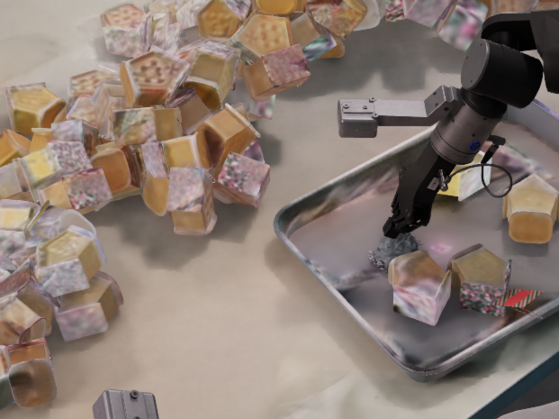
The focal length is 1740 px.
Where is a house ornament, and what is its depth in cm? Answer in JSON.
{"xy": [491, 295], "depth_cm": 199.4}
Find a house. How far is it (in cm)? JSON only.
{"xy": [415, 279], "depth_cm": 200.2}
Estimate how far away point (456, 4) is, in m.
2.332
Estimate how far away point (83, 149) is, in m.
2.121
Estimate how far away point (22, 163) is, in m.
2.090
